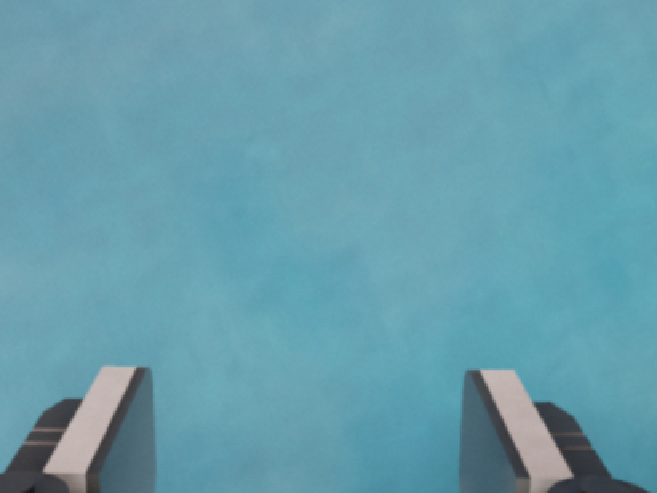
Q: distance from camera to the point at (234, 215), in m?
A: 0.211 m
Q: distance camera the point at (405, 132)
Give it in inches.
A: 8.4 in
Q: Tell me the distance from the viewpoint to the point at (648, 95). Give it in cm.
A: 21.5 cm
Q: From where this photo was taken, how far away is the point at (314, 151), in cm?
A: 21.3 cm
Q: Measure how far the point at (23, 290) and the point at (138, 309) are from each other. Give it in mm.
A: 24 mm
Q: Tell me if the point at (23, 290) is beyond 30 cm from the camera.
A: no
